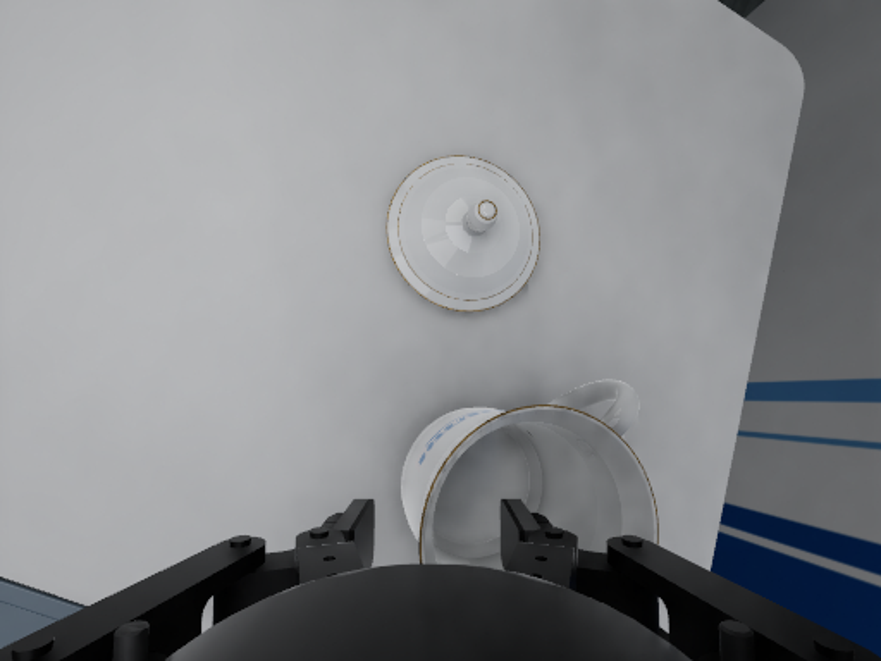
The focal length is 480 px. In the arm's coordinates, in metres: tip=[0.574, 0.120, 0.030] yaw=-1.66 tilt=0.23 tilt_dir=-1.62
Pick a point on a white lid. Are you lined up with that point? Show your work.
White lid: at (443, 222)
Spot straight below the gripper: (432, 524)
Offset right in the picture: about 0.020 m
Offset up in the picture: about 0.134 m
Picture right, in the arm's axes = (cos(yaw), sin(yaw)) = (cos(-1.66), sin(-1.66)) = (-0.089, -0.996)
Picture up, in the arm's axes = (-sin(yaw), cos(yaw)) = (0.996, -0.089)
Move = offset right * picture right + offset up * picture up = 0.020 * (-0.089, -0.996) + 0.134 * (0.996, -0.089) = (0.132, -0.032) m
New position = tip + move = (0.574, 0.120) + (0.132, -0.032) = (0.706, 0.088) m
Distance to move = sqrt(0.132^2 + (-0.032)^2) = 0.136 m
Lined up (within 0.02 m)? 0.136 >= 0.02, so no
